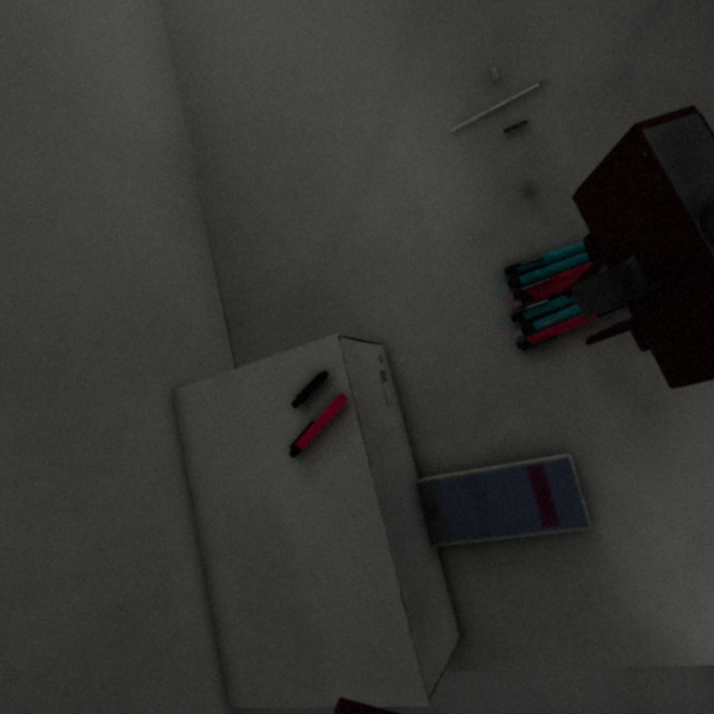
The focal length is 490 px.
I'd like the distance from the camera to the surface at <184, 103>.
Roughly 730mm.

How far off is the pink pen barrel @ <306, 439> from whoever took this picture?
Roughly 467mm.

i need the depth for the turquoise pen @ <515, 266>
Roughly 513mm.

